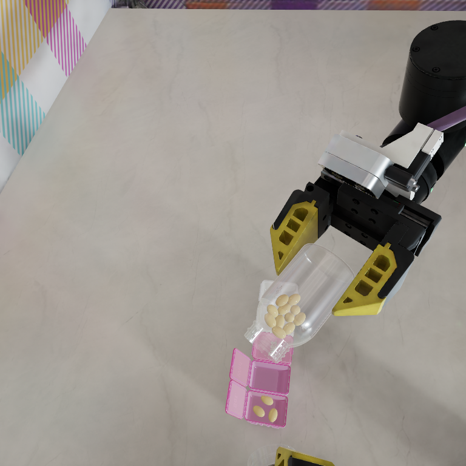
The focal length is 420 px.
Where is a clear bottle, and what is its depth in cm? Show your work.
Position in the image: (278, 308)
Edges: (259, 350), (337, 256)
Size in the image = √((337 - 259)² + (350 - 256)²) = 122 px
Physical size ≈ 9.3 cm
Depth = focal length × physical size / size in the image = 420 × 9.3 / 122 = 32.0 cm
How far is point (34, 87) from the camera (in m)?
0.649
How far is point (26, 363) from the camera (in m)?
0.469
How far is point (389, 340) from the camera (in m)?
0.425
